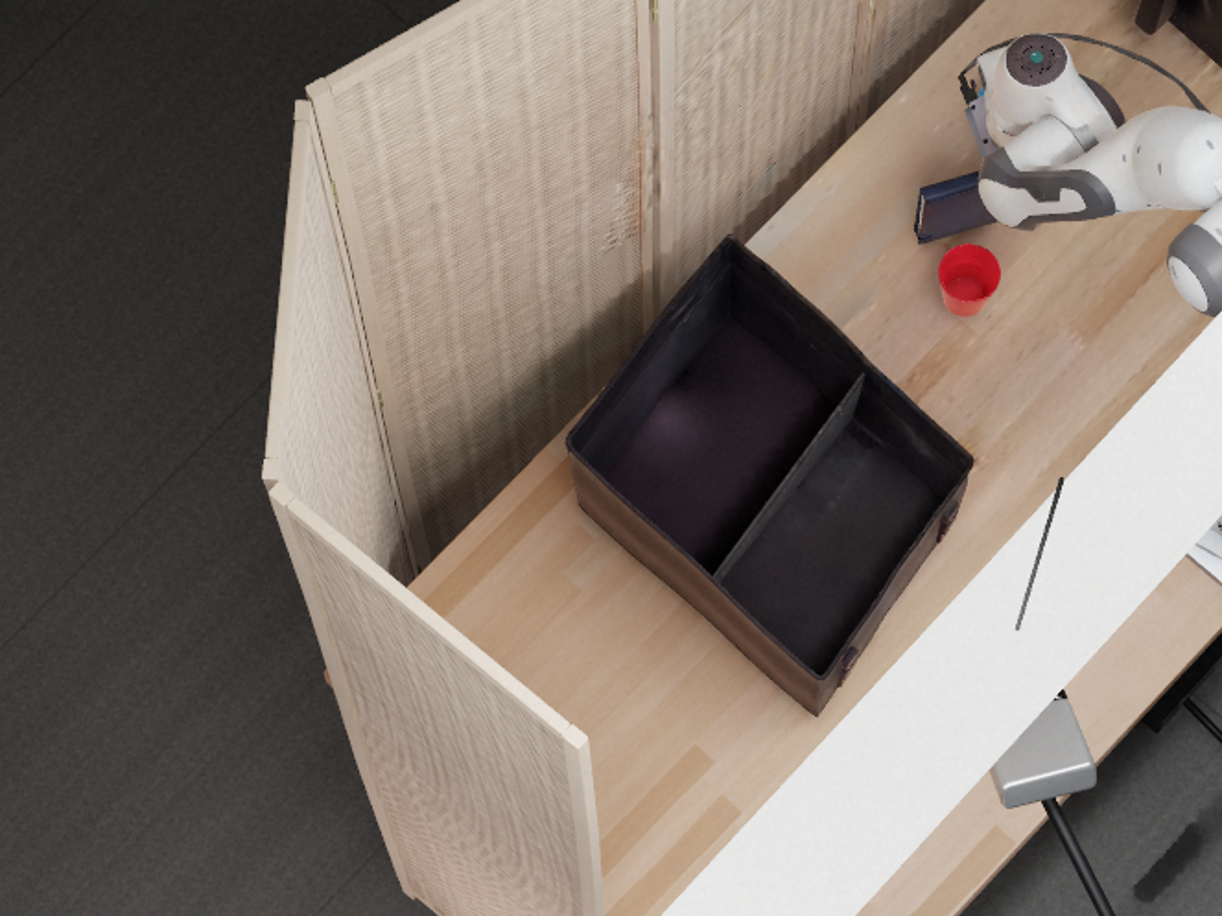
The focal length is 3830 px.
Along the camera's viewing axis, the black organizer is 4.58 metres out.
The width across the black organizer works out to 0.43 metres.
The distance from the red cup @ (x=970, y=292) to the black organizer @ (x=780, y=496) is 0.40 metres.
